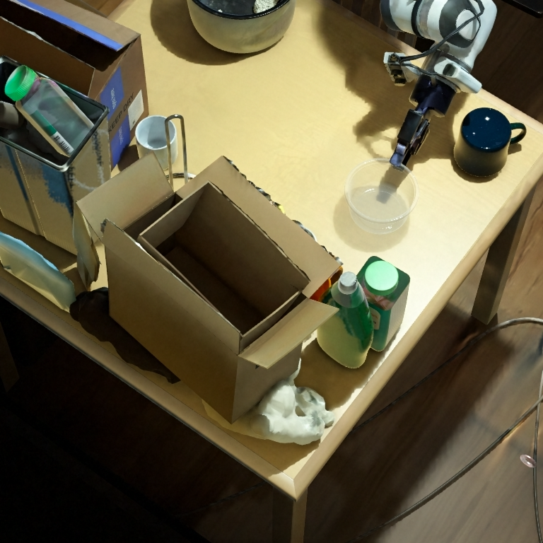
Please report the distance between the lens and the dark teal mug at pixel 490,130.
It's 2.87 m away.

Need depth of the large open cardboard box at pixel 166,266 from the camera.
The large open cardboard box at pixel 166,266 sits about 2.38 m away.

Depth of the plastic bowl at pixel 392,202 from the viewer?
Estimated at 2.90 m.

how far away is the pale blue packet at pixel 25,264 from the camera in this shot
I'd estimate 2.72 m.

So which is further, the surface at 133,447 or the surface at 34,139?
Probably the surface at 133,447.

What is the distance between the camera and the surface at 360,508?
The depth is 3.44 m.

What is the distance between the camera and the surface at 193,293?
About 2.35 m.

